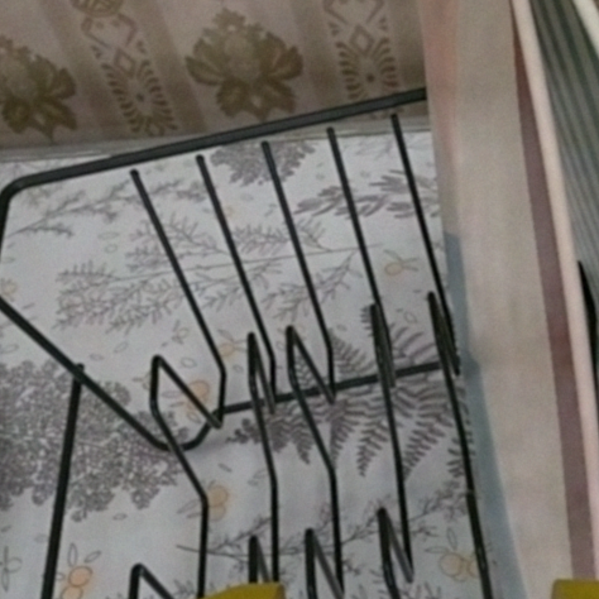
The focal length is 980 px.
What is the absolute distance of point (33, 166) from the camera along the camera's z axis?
0.605 m

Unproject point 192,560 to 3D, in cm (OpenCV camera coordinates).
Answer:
(-4.2, 10.4, 39.3)

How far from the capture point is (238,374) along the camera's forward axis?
453mm

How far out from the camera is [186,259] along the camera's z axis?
0.515m

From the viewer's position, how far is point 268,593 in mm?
102

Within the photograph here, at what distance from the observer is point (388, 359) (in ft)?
1.213

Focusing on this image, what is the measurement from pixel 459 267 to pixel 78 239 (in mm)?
248

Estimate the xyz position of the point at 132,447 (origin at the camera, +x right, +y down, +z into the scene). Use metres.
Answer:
(-0.073, 0.066, 0.440)

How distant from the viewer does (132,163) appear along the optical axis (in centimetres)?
38.5

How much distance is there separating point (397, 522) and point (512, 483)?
0.094 m

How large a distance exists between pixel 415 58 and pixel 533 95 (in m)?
0.418

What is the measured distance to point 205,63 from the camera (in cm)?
58.4

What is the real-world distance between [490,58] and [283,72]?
370 mm

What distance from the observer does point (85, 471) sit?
1.437 feet

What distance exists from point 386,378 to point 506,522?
0.069m

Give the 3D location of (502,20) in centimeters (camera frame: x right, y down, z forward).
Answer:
(4.1, -5.6, 19.8)

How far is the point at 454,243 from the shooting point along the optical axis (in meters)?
0.379
